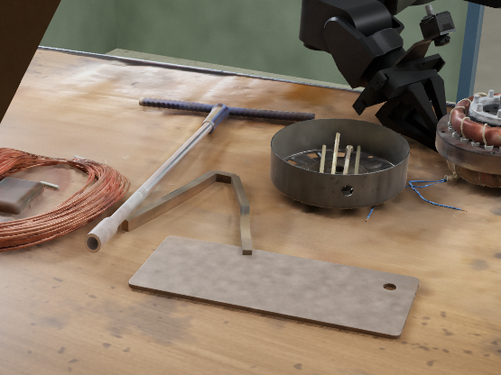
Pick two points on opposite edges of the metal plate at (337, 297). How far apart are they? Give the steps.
Actual size ≈ 23.4 cm
Edges: (148, 258), (410, 309)
Size in the image = √((410 − 148)² + (309 − 258)²) = 267 px
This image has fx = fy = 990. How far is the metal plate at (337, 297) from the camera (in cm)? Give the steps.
Distance = focal length × actual size ÷ size in the image = 990 × 23.4 ÷ 267 = 86.8 cm
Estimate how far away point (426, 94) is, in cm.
110.1
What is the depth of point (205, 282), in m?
0.859
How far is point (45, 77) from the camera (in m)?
1.374
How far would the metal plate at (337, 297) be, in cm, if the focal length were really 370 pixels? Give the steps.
Distance = focal length × actual size ÷ size in the image = 370 × 23.4 ÷ 267 = 32.4 cm
